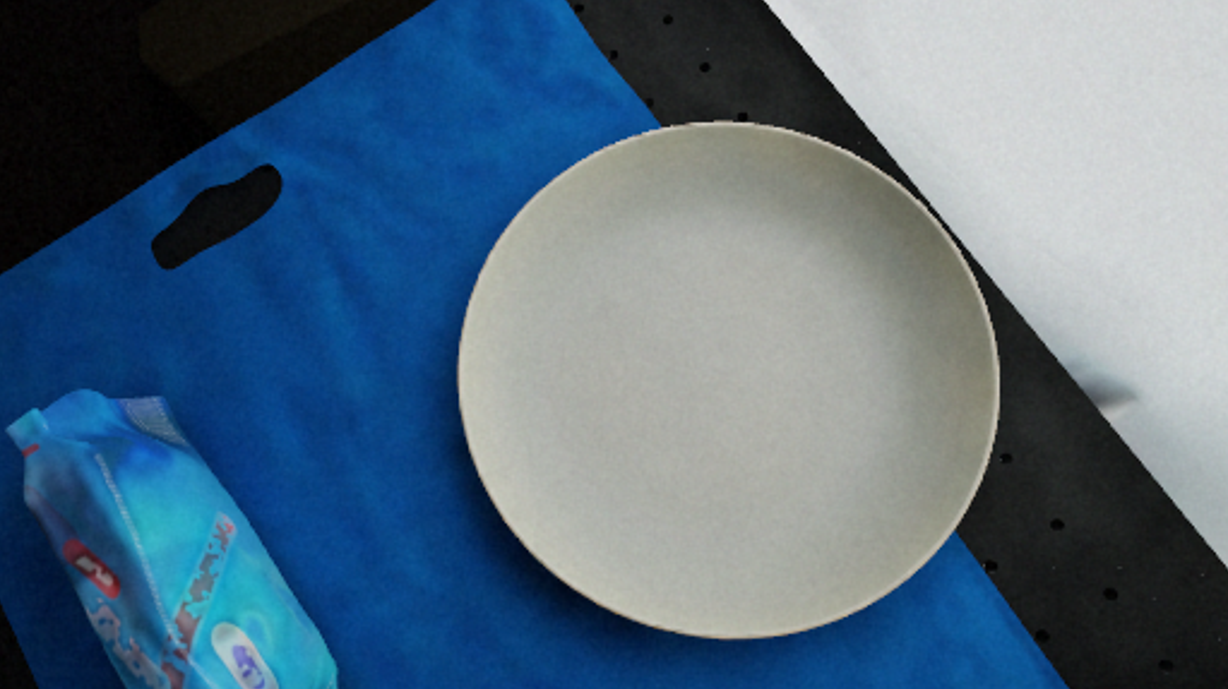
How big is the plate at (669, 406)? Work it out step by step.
Physical size ≈ 20.3 cm
Opposite edges: (459, 380), (999, 380)
Apparent size = 999 - 459 = 540 px
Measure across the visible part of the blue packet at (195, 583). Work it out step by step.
Physical size ≈ 7.2 cm
Opposite edges: (99, 638), (263, 546)
Apparent size = √((263 - 99)² + (638 - 546)²) = 188 px
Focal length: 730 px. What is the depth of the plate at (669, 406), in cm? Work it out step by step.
Depth = focal length · physical size / apparent size = 730 · 20.3 / 540 = 27.4 cm
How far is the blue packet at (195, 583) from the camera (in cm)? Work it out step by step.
Depth = focal length · physical size / apparent size = 730 · 7.2 / 188 = 28.0 cm
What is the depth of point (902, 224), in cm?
28.7
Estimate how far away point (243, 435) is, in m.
0.324
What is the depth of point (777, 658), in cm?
28.2
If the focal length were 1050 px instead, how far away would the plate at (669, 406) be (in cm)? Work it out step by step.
Depth = focal length · physical size / apparent size = 1050 · 20.3 / 540 = 39.5 cm
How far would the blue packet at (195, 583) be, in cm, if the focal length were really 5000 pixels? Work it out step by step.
Depth = focal length · physical size / apparent size = 5000 · 7.2 / 188 = 191.5 cm
